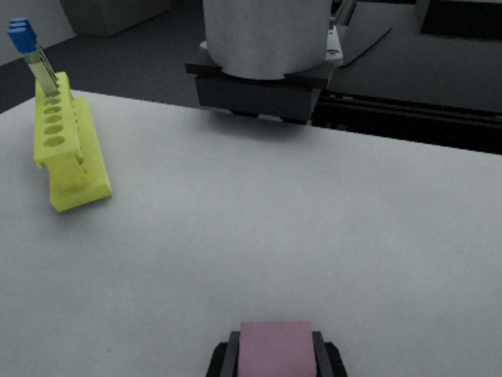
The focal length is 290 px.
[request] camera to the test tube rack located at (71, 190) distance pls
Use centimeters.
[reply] 25 cm
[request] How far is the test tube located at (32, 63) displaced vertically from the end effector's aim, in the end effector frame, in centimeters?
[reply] Up 19 cm
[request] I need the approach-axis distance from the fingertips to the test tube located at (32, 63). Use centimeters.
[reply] 16 cm
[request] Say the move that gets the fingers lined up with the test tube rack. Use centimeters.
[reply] Left 18 cm / up 7 cm
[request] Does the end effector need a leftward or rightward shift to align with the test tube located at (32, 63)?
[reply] Left
